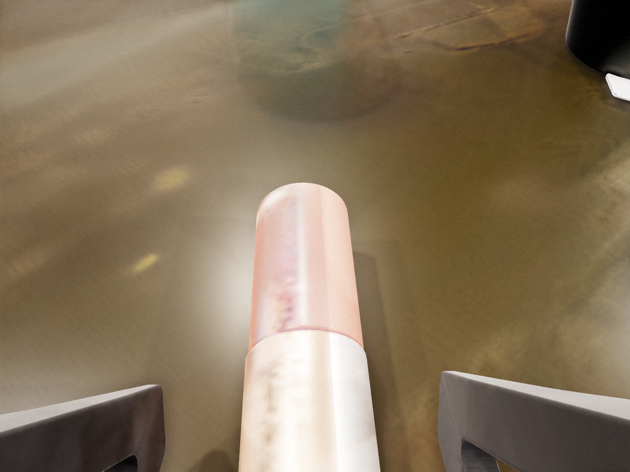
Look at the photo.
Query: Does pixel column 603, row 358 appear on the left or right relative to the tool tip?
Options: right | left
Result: right
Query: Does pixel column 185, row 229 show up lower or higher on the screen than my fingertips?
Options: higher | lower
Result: higher
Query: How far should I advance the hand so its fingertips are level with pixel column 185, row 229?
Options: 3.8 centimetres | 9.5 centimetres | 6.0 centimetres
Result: 6.0 centimetres
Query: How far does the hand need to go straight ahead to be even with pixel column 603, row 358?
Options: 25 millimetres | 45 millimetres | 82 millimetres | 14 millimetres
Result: 25 millimetres
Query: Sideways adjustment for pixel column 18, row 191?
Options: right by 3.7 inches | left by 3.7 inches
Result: left by 3.7 inches
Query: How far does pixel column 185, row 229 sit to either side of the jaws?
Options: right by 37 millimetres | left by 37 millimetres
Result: left by 37 millimetres
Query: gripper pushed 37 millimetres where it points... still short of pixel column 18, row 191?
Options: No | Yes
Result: Yes
